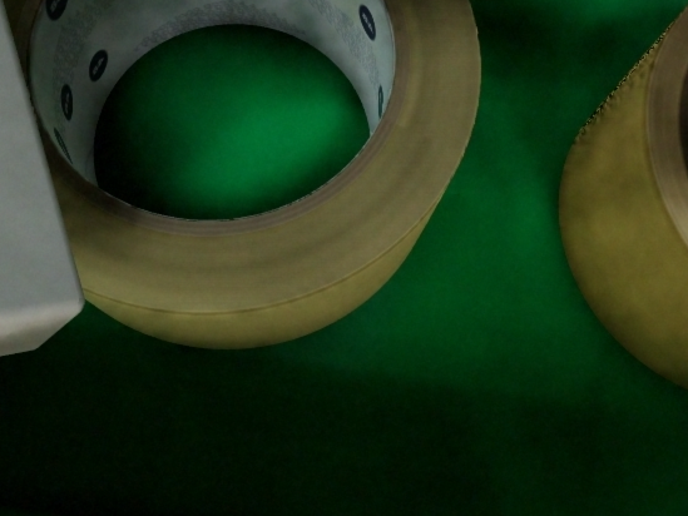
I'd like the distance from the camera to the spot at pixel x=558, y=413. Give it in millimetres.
approx. 177 millimetres
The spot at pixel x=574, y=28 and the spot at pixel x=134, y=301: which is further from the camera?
the spot at pixel x=574, y=28
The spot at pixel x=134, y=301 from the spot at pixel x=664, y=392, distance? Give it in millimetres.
approx. 134 millimetres
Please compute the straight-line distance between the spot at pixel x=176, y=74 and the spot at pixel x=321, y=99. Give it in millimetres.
approx. 42 millimetres
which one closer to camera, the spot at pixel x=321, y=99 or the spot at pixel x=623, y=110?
the spot at pixel x=623, y=110
